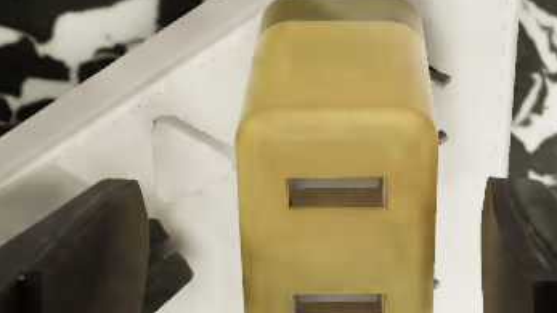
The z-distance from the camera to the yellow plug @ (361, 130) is 13.5 centimetres.
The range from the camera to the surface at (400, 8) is 16.7 centimetres.
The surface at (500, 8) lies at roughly 17.2 centimetres from the camera.
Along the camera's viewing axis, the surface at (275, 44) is 15.5 centimetres out.
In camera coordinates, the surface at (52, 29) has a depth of 23.6 centimetres.
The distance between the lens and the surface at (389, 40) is 15.4 centimetres.
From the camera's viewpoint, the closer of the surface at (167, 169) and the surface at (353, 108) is the surface at (353, 108).
